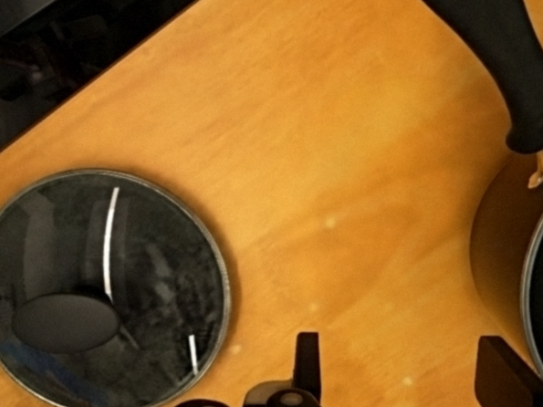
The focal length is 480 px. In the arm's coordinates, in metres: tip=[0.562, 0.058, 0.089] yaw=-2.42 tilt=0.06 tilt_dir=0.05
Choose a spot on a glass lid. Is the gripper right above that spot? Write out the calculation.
Glass lid: at (138, 311)
Spot straight below the gripper: (362, 245)
Offset right in the image ≈ -0.139 m
Offset up in the image ≈ -0.041 m
Image right, in the arm's axes = (cos(yaw), sin(yaw)) = (cos(-2.42), sin(-2.42)) = (-0.751, -0.661)
Image up, in the arm's axes = (-sin(yaw), cos(yaw)) = (0.661, -0.751)
Move = offset right × image right + offset up × image up = -0.139 × (-0.751, -0.661) + (-0.041) × (0.661, -0.751) = (0.077, 0.123) m
New position = tip + move = (0.562, 0.058) + (0.077, 0.123) = (0.639, 0.181) m
Length of the move = √(0.077² + 0.123²) = 0.145 m
Lined up (within 0.02 m)? 0.145 ≥ 0.02, so no
